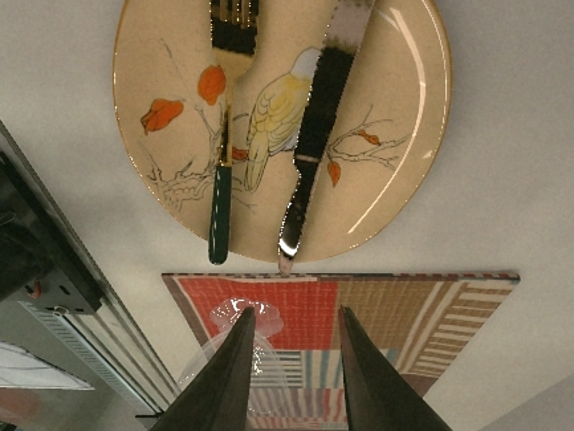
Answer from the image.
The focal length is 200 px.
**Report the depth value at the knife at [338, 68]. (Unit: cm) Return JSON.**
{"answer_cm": 9.9}

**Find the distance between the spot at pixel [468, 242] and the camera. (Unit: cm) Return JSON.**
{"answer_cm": 19.2}

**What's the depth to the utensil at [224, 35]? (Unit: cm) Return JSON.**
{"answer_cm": 10.6}

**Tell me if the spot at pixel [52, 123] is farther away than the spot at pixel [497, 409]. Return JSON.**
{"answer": false}

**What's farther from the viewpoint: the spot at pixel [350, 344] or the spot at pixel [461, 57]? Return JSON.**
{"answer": "spot at pixel [461, 57]"}

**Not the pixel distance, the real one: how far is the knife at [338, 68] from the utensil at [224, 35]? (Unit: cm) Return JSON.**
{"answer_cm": 6.4}

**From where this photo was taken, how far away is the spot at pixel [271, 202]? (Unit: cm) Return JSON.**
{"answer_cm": 16.9}

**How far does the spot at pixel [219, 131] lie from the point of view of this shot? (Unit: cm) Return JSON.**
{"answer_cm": 14.1}

